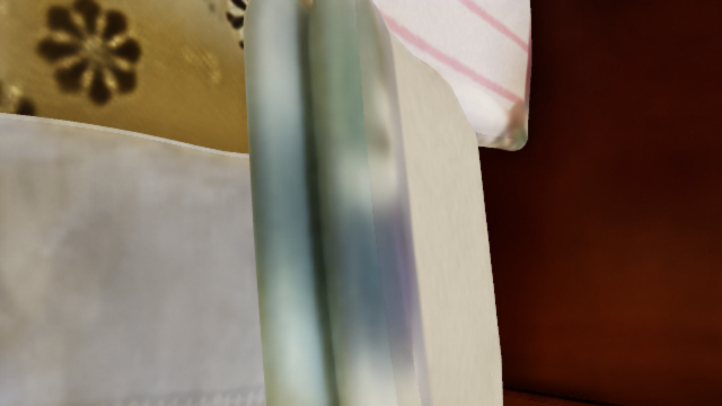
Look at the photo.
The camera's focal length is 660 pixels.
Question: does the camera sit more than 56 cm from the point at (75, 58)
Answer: No

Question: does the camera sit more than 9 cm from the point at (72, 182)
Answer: Yes

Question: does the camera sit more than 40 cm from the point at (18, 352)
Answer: No

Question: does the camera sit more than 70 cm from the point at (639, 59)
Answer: No

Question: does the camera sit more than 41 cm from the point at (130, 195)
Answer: No

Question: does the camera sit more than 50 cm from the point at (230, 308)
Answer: No

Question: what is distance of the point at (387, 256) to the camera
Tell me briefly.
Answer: Seen from the camera, the point at (387, 256) lies at a depth of 9.1 cm.

